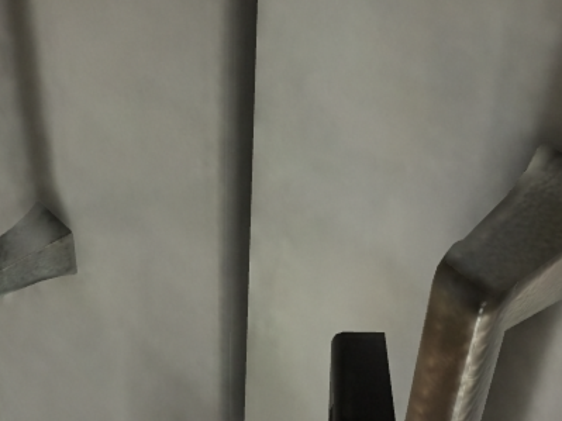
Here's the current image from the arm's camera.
Of point column 168, row 168 and point column 6, row 71, the camera is closer to point column 168, row 168.
The depth of point column 3, row 372 is forty-eight centimetres.
Measured in 3D, the distance from point column 379, row 114 to point column 3, row 372 is thirty-one centimetres.
The z-distance from the camera to point column 510, row 362 is twenty-two centimetres.
From the viewpoint of this photo, point column 278, row 289 is twenty-eight centimetres away.
The camera's distance to point column 347, row 318 comes out to twenty-six centimetres.
The image puts point column 379, row 114 at a depth of twenty-two centimetres.
